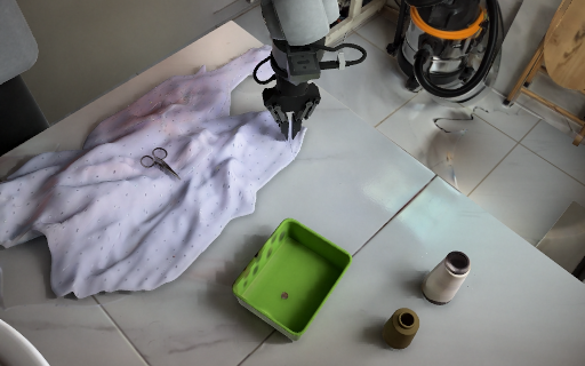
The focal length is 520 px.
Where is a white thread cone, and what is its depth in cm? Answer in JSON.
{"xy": [445, 278], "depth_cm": 72.2}
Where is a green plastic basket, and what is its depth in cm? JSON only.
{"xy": [320, 267], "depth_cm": 81.1}
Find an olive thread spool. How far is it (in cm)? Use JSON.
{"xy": [403, 335], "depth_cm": 69.9}
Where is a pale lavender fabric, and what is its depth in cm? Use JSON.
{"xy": [99, 239], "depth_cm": 79.7}
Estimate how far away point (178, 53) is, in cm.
106.3
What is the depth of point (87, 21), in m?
1.924
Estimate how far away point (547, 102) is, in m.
2.059
